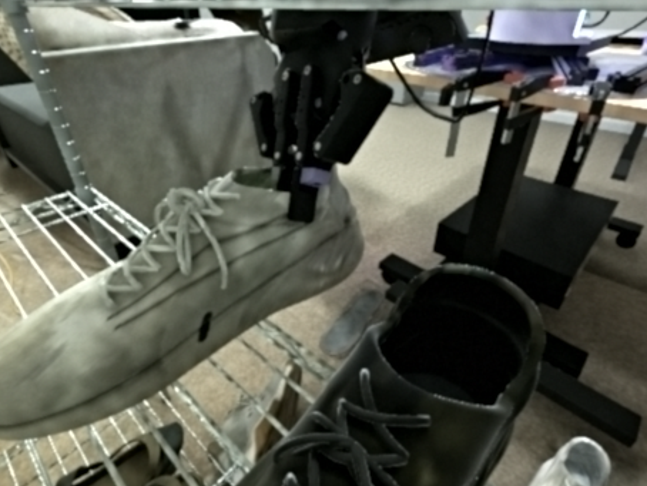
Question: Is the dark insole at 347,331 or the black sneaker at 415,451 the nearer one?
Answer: Closer: the black sneaker

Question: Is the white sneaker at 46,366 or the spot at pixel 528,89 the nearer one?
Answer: Closer: the white sneaker at 46,366

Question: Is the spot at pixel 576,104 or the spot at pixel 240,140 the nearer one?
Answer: Closer: the spot at pixel 576,104

